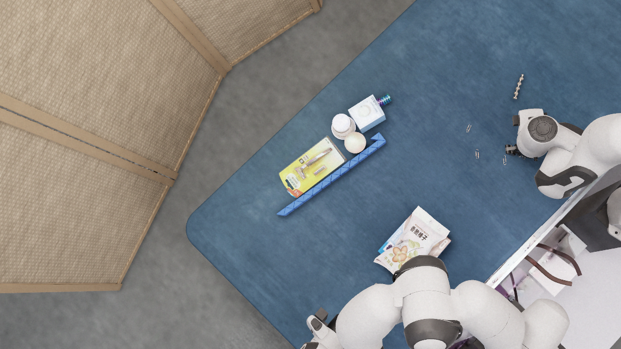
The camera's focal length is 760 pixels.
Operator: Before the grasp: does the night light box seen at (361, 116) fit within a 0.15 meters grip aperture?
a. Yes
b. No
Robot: a
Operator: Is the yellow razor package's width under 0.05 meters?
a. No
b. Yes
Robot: a
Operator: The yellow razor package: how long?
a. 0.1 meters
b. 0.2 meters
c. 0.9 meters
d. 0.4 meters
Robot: b
